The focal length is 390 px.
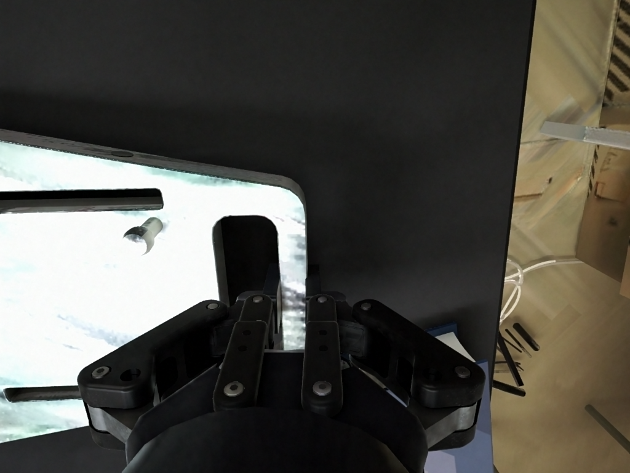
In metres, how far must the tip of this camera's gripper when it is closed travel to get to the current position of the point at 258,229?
0.042

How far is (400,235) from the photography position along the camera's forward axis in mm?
250

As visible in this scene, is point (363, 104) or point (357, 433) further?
point (363, 104)

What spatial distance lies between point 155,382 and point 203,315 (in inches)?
1.22

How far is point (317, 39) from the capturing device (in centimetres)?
20.1

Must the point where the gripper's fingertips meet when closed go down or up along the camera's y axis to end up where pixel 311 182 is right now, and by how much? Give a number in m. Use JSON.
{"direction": "up", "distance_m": 0.056}

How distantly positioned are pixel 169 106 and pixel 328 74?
8.5 cm

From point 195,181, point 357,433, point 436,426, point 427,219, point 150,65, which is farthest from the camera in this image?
point 427,219

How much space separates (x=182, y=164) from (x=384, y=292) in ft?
0.503

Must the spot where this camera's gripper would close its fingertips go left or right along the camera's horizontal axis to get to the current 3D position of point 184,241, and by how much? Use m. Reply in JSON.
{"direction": "left", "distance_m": 0.051}

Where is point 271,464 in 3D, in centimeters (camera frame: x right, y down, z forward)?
(-0.7, 3.9, 6.7)

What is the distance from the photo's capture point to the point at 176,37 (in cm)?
19.1

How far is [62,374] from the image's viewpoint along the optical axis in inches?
8.21

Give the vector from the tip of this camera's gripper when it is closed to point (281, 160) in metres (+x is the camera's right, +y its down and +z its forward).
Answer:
(-0.008, -0.067, 0.007)

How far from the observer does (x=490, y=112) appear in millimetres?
229

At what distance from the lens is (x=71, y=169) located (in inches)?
6.67

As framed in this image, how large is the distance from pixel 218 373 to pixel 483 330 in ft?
0.741

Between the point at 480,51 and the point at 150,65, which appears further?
the point at 480,51

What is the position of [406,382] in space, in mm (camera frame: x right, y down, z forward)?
(35, 56, 149)

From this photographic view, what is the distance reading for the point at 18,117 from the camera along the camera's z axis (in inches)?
7.63

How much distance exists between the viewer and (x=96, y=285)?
0.190 metres

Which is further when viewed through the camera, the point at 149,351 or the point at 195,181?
the point at 195,181

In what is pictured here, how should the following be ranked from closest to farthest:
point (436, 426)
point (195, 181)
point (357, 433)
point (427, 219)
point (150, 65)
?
point (357, 433) → point (436, 426) → point (195, 181) → point (150, 65) → point (427, 219)

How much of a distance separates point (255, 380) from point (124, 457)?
235mm

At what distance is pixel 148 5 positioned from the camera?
0.185 meters

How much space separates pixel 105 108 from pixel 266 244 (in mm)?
111

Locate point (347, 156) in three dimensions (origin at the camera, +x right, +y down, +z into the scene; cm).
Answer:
(1.9, -4.6, 22.5)
